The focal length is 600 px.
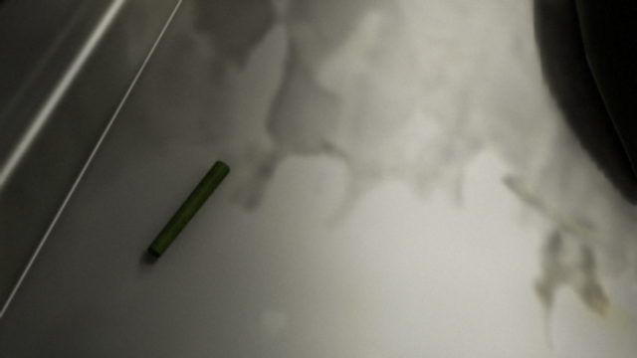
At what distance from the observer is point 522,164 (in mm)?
182

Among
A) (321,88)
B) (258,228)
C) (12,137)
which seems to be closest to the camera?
(12,137)

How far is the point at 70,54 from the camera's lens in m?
0.140

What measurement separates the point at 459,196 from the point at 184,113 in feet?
0.259

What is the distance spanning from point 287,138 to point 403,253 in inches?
1.72

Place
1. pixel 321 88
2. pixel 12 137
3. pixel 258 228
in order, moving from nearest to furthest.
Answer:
1. pixel 12 137
2. pixel 258 228
3. pixel 321 88

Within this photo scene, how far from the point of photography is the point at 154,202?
0.466 feet

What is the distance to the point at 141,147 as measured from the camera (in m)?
0.149

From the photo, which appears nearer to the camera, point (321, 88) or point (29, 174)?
point (29, 174)

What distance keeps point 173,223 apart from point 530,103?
0.411 feet

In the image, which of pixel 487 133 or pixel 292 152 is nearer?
pixel 292 152

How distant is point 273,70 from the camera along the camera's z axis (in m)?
0.175

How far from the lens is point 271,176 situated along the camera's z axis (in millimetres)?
155

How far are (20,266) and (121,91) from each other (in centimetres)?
5.2

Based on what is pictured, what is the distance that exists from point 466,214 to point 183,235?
0.252 ft

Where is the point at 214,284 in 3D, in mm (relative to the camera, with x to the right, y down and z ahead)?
(-23, 24, 135)

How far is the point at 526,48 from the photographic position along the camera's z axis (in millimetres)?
214

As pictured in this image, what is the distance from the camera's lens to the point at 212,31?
0.581 ft

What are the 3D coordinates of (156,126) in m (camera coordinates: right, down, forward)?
(-0.041, -0.013, 0.154)

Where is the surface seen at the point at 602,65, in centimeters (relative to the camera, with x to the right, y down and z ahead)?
(9.3, -3.7, 19.7)

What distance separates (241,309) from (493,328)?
6.3 cm

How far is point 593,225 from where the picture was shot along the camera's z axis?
0.578 feet

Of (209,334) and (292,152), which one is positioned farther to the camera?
(292,152)
